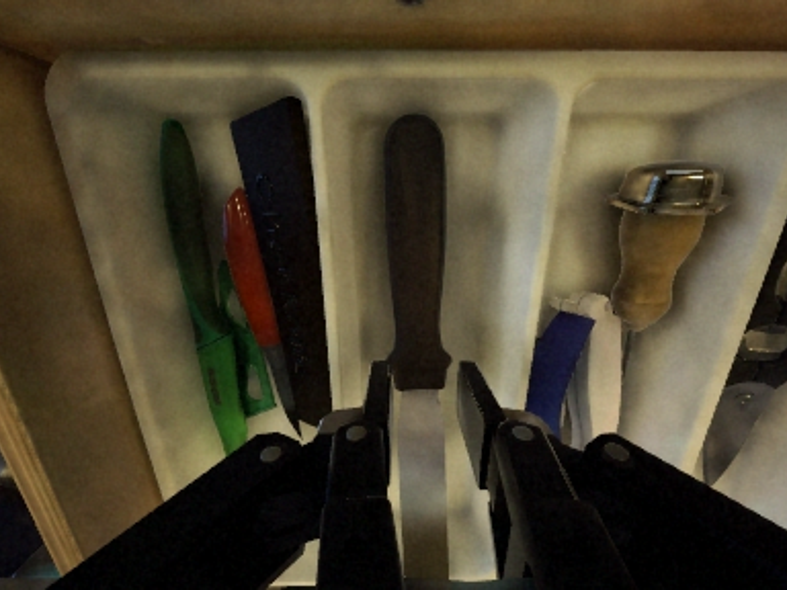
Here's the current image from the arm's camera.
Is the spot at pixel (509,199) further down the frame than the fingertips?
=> No
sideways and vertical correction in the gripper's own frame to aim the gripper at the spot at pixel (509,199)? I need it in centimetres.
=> 4.5 cm right, 6.8 cm up
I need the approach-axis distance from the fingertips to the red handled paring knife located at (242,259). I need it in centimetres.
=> 6.1 cm
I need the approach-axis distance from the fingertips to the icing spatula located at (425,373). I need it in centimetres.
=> 4.2 cm
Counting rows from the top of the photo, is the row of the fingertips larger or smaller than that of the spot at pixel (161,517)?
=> Smaller
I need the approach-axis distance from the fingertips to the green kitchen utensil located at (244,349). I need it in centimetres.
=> 6.9 cm
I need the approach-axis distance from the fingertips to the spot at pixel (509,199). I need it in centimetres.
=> 5.3 cm
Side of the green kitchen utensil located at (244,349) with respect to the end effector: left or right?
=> Left
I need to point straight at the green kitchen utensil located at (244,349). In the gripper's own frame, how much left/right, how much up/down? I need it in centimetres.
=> 10.0 cm left, 1.7 cm down
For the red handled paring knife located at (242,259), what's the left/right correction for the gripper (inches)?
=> 3.6 in left
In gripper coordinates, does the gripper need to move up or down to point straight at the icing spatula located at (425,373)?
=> Down
